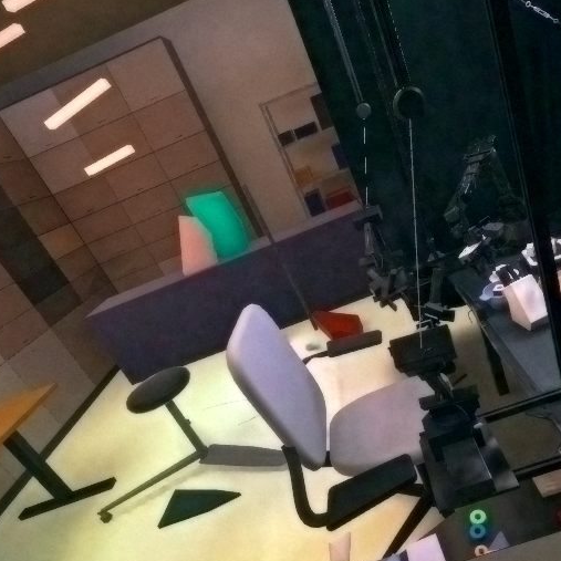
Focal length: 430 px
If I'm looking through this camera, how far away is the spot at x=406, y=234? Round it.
Approx. 6 feet

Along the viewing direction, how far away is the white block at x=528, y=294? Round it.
Approx. 4 feet

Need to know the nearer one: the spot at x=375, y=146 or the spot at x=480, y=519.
The spot at x=480, y=519

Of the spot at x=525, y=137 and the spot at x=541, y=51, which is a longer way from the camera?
The spot at x=541, y=51

